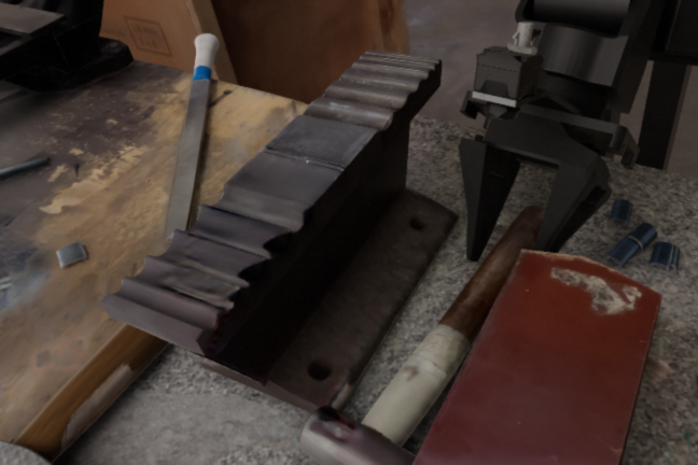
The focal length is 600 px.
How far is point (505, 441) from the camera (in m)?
0.252
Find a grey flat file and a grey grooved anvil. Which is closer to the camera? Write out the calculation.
Grey flat file: pixel (185, 193), depth ≈ 55.8 cm
Grey grooved anvil: pixel (340, 215), depth ≈ 37.3 cm
Compare the depths: 37.3 < 55.8
Closer to the camera: grey grooved anvil
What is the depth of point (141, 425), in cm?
35.2
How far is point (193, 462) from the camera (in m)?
0.331
